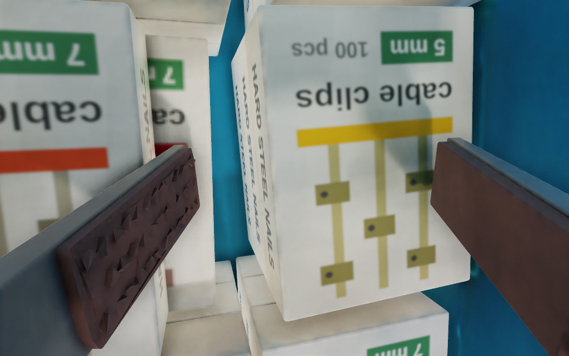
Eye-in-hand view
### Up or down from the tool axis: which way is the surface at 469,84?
Up

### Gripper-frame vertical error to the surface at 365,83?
2.6 cm up

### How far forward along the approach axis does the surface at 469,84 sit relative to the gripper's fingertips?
2.0 cm

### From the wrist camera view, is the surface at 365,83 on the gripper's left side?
Nope

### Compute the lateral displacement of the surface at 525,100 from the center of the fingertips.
6.2 cm to the right

